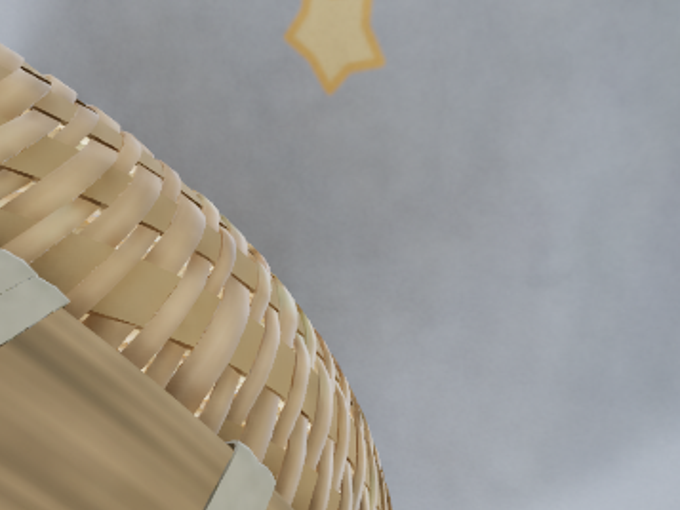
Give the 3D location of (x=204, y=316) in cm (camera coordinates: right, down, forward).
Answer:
(-1.5, 0.7, 6.3)

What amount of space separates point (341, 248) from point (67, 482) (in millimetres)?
145

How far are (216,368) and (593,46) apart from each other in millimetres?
131

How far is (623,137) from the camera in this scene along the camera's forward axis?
12.8cm

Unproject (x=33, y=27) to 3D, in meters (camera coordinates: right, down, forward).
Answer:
(-0.113, -0.089, 0.207)

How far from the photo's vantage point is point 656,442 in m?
0.156

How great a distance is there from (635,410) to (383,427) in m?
0.097

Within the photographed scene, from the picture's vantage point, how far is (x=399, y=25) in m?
0.146

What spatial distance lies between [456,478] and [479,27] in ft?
0.562

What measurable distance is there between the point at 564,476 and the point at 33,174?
191 millimetres

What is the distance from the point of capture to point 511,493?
0.189 metres

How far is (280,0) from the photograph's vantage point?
0.526ft

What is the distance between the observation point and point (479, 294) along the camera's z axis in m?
0.166

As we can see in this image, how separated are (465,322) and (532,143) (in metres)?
0.069

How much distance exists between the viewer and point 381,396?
0.653 feet

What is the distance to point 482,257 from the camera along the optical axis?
16.1 centimetres

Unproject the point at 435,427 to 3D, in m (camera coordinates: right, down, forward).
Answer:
(0.040, 0.067, 0.193)

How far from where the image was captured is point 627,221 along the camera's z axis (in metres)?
0.136
